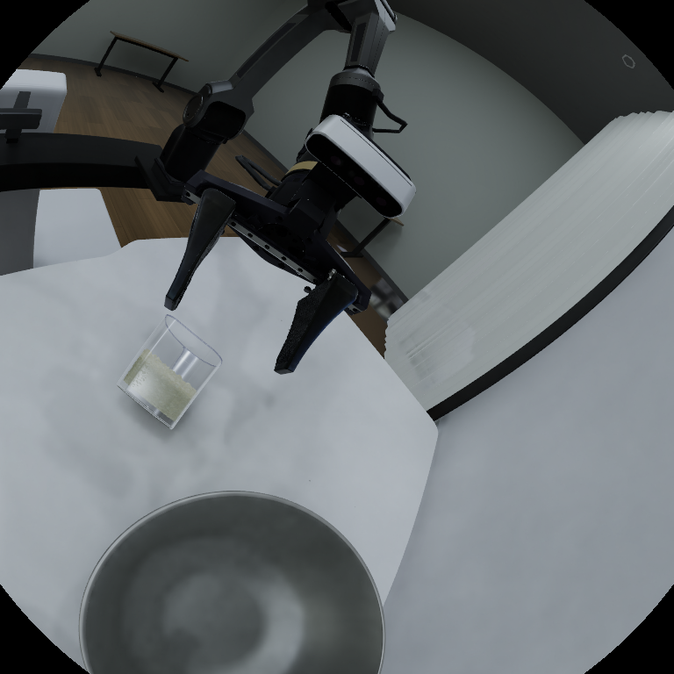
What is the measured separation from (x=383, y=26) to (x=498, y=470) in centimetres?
61.3

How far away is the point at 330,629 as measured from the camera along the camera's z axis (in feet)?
0.53

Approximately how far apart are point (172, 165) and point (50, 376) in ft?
1.22

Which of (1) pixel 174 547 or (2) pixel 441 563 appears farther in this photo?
(2) pixel 441 563

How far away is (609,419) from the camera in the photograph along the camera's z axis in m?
0.24

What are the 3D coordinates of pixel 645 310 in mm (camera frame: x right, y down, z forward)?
(530, -46, 288)

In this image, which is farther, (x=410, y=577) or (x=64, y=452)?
(x=410, y=577)

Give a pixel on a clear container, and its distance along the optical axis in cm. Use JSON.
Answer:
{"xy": [160, 362], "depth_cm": 20.6}

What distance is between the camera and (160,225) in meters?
1.44

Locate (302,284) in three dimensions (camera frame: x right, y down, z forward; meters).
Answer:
(-0.072, -0.109, 0.592)

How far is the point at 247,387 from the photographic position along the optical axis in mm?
337

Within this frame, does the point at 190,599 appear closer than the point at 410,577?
Yes

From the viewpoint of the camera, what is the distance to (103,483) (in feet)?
0.52

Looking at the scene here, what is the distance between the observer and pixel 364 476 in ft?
1.23

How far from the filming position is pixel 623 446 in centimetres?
18.9

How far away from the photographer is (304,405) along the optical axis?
38.7cm

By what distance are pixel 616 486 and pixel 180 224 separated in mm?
2120

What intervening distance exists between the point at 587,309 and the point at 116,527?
2.716 ft
